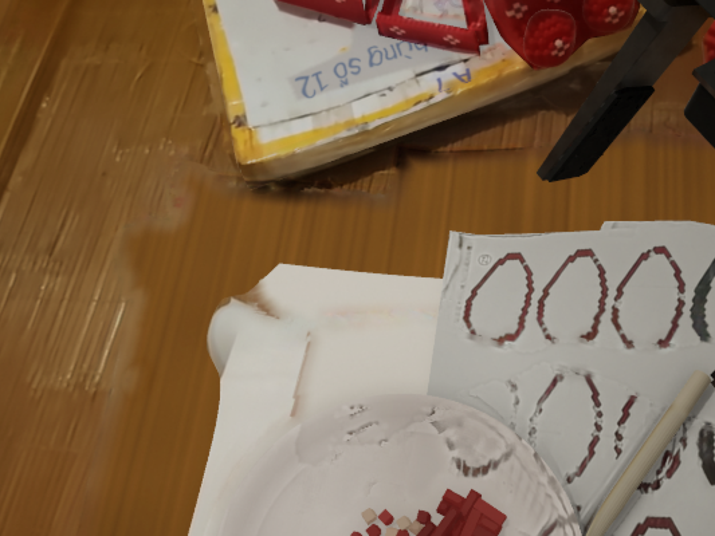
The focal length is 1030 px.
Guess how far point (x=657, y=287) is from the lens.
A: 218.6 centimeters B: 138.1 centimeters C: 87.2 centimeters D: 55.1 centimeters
D: 55.1 centimeters
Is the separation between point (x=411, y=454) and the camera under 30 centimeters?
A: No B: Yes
A: No
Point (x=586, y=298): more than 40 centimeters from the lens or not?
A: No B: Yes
B: Yes
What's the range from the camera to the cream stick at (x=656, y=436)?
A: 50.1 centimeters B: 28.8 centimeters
A: 50.1 centimeters
